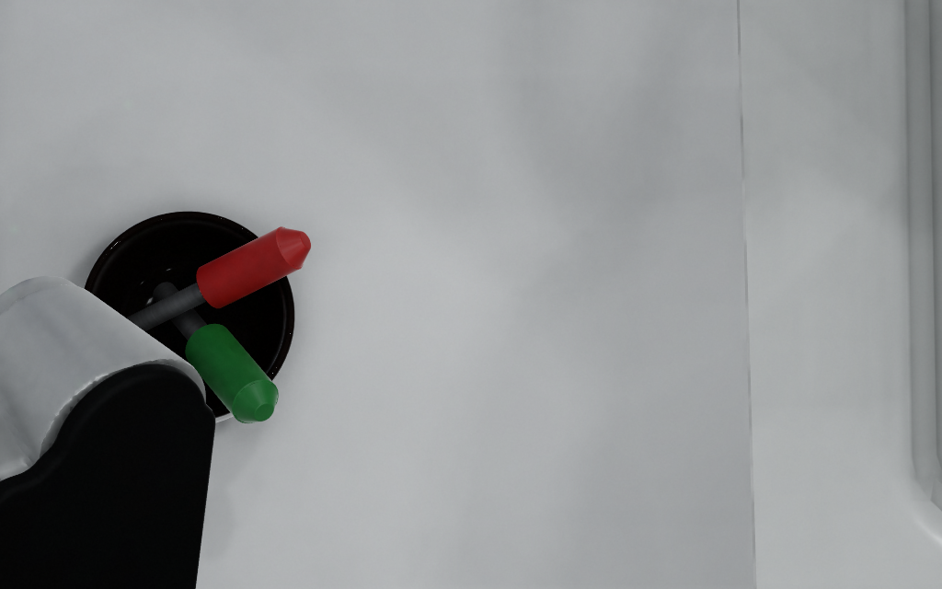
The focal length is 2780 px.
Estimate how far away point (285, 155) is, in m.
0.696
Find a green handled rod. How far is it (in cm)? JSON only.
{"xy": [205, 341], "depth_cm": 65.3}
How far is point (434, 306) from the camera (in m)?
0.692
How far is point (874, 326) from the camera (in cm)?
116.3
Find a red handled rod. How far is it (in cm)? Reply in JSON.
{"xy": [271, 259], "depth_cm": 64.9}
